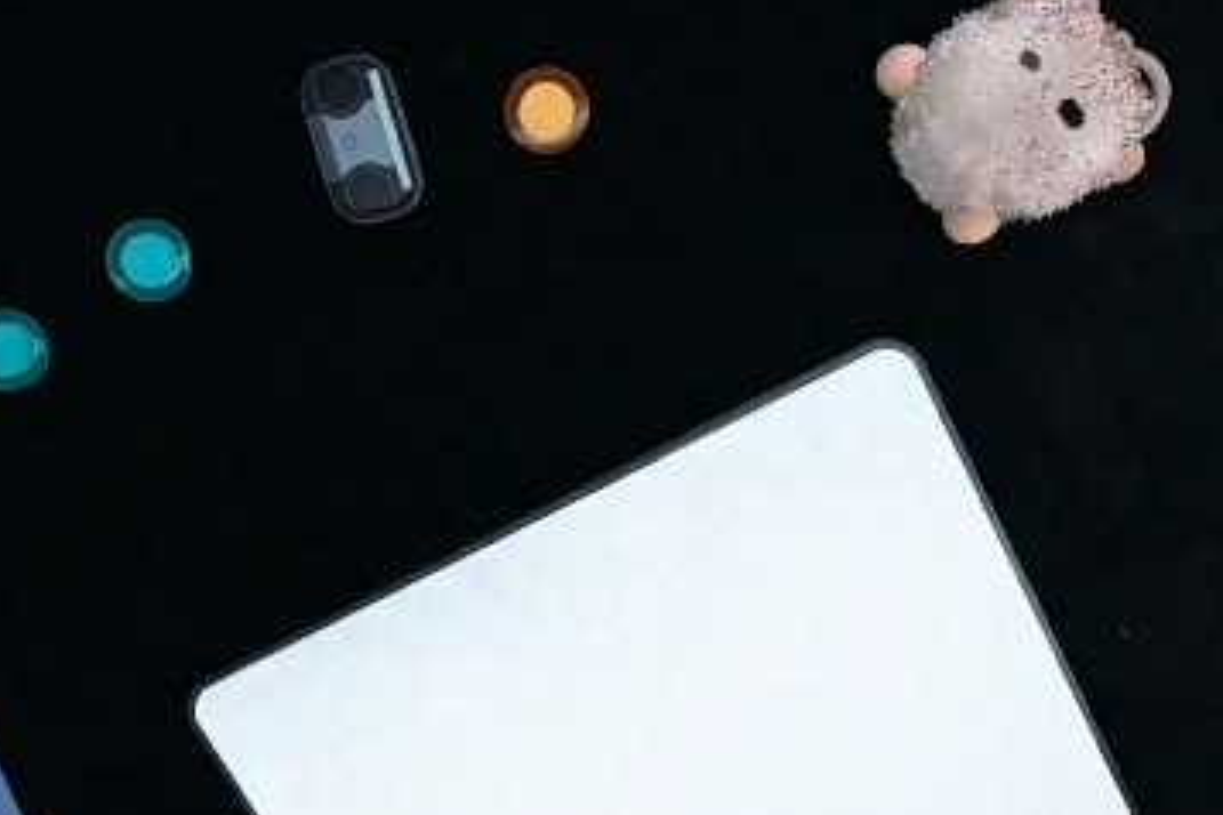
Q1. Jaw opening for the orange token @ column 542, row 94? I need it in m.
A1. Just about 0.028 m.

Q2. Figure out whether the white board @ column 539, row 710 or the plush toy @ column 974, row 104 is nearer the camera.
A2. Should be the plush toy.

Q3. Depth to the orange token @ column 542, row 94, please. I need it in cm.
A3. I'd estimate 29.9 cm.

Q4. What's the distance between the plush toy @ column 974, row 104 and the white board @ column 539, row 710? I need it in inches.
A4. approx 10.1 in

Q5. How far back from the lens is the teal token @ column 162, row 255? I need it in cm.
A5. 30.8 cm, roughly.

